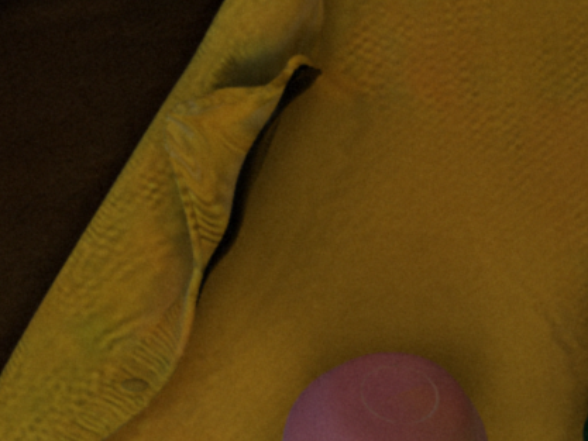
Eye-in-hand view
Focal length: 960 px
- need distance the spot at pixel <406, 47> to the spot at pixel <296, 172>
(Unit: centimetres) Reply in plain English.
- About 3.6 centimeters, straight-line.
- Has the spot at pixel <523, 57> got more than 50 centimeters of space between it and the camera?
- No.
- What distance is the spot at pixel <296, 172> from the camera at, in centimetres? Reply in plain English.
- It's roughly 21.1 centimeters from the lens.
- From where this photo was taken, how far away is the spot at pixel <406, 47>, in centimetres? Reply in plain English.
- Depth: 20.5 centimeters.
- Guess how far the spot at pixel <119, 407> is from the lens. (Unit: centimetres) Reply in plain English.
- 21.9 centimeters or so.
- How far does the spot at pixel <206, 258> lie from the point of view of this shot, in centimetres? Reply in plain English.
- Its depth is about 19.4 centimeters.
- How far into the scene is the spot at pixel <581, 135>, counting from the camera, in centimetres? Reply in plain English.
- Somewhere near 20.6 centimeters.
